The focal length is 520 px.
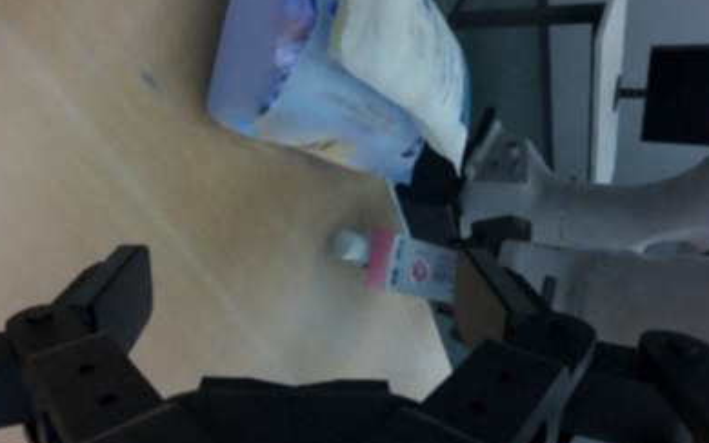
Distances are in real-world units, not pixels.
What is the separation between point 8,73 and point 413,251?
39.7 centimetres

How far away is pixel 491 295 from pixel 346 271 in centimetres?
44.0

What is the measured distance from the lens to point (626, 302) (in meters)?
0.371

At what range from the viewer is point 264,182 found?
1.352 ft

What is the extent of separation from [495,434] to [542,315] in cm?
4.6

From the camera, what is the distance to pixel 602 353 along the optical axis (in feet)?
0.352

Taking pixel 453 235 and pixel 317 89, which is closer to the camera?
pixel 317 89

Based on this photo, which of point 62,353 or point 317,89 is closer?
point 62,353

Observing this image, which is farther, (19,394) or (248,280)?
(248,280)

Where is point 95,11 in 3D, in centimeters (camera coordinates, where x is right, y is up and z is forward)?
(-13.9, 11.2, 26.1)

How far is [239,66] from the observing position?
314mm

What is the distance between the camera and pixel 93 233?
28.4 cm

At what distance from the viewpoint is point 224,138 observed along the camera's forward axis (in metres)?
0.364

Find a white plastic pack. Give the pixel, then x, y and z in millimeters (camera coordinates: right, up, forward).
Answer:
(429, 75), at (46, 92, 329)

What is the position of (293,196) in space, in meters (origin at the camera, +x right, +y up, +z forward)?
(-0.054, 0.022, 0.451)

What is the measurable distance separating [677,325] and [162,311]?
31.7 centimetres

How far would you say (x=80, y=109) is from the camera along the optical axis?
0.264 m

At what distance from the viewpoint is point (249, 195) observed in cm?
39.9
